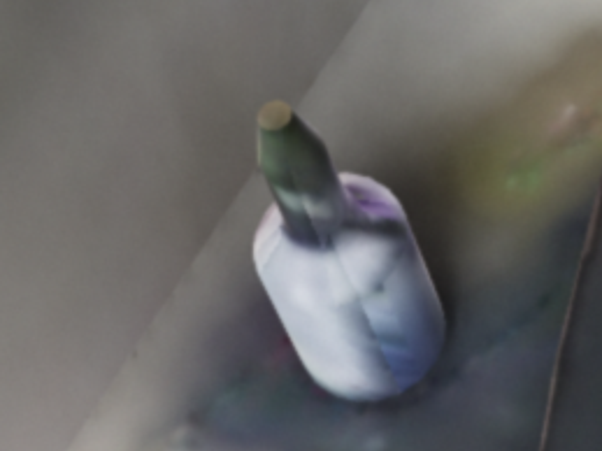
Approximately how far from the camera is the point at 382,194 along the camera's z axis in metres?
0.337

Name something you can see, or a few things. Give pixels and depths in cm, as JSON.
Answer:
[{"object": "dropper bottle", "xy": [370, 326], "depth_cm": 33.7}]

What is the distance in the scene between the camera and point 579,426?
319 millimetres

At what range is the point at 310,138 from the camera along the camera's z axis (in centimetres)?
31.8

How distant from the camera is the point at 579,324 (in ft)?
1.069

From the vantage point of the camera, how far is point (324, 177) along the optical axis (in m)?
0.322

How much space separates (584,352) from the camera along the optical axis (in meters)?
0.323
